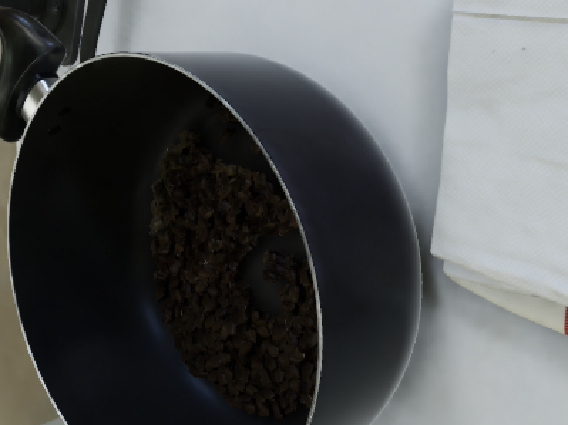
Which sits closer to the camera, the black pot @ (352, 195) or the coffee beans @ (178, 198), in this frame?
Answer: black pot
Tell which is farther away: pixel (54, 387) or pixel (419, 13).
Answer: pixel (54, 387)
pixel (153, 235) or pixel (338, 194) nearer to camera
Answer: pixel (338, 194)
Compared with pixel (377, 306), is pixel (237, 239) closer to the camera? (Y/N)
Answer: N
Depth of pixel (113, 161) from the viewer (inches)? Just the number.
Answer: 23.4
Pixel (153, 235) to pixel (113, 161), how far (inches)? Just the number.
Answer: 2.2
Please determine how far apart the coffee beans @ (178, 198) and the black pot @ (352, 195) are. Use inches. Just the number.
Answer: 7.1
